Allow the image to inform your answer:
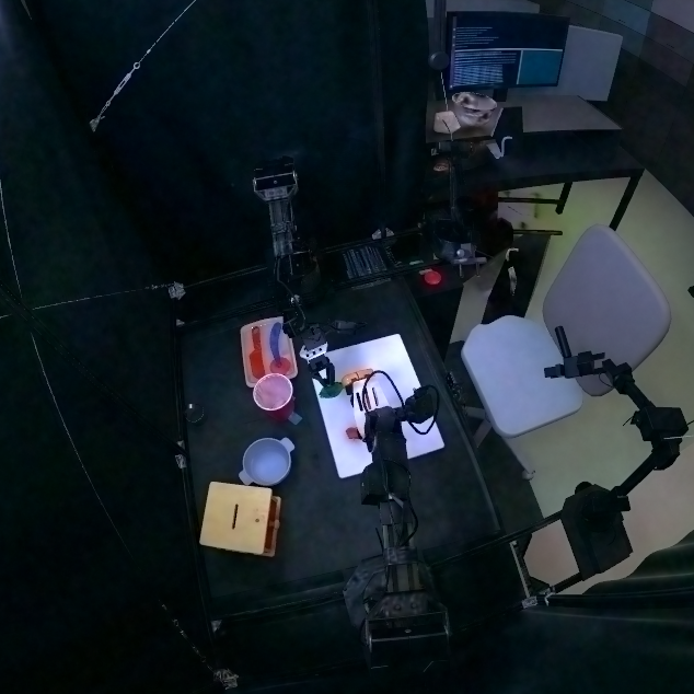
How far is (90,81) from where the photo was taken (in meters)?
0.679

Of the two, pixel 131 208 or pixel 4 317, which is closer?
pixel 4 317

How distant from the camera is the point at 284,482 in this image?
0.966 metres

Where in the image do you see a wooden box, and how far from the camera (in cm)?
[254,525], 80.6 cm

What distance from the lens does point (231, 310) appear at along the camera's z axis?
1.247 metres

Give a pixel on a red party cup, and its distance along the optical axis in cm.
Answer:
[273, 388], 104.8 cm

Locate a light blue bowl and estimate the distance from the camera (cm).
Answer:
(262, 466), 98.8 cm

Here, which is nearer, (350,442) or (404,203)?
(350,442)

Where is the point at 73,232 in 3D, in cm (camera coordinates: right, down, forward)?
(-56.0, -24.2, 68.7)

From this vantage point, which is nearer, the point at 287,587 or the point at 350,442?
the point at 287,587

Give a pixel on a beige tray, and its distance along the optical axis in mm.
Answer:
[284, 343], 1186 mm

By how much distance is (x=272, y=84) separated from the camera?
0.868 meters

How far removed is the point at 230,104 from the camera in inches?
34.32

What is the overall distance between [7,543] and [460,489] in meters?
0.916

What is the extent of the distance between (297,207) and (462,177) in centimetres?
52.7

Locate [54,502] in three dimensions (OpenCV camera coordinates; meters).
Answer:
(-0.411, 0.219, 0.440)

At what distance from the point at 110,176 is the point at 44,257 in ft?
1.471

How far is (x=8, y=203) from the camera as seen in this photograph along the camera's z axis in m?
0.463

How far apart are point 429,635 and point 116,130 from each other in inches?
46.74

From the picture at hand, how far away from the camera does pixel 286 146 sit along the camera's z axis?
1.078 meters

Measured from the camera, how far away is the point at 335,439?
1014 millimetres
